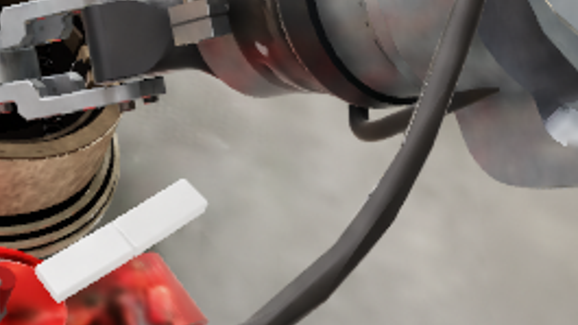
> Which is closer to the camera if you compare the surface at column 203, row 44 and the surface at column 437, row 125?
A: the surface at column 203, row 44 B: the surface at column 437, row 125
B
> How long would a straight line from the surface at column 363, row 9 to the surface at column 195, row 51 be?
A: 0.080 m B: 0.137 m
A
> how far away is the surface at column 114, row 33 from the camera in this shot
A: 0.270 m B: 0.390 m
B
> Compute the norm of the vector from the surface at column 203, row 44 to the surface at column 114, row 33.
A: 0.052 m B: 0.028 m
B
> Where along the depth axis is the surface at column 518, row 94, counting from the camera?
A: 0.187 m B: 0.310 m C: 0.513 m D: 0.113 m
B
